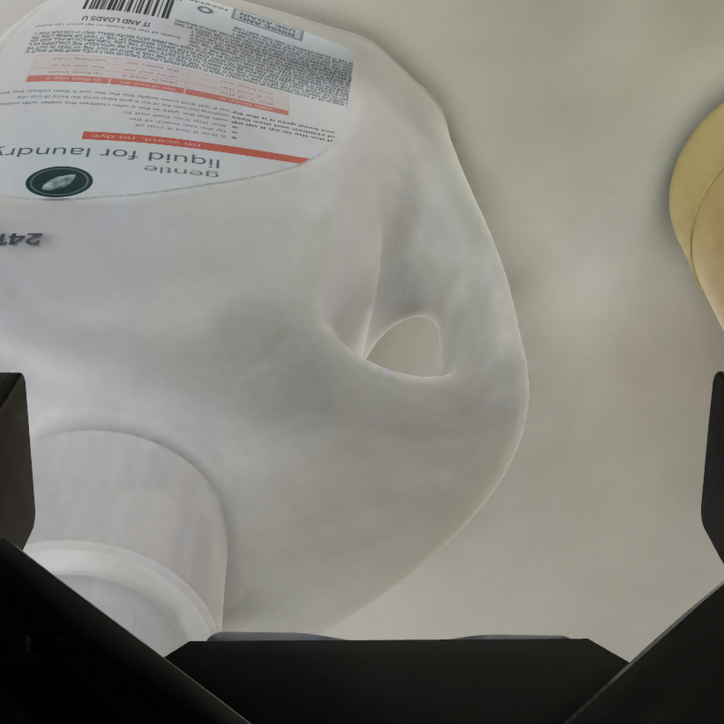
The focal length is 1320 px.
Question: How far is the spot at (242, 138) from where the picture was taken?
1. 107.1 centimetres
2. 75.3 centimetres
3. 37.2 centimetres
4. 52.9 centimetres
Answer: 3.

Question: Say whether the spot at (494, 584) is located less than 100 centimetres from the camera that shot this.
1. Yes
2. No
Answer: 1.

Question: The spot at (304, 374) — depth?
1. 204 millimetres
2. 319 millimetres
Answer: 2.

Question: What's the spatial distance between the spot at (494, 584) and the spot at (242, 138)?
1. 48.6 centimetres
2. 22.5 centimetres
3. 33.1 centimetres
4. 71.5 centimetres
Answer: 3.

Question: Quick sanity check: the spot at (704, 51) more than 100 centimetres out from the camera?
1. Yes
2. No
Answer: 2.

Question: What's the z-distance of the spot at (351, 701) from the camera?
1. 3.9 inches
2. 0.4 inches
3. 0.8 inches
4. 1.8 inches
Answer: 1.

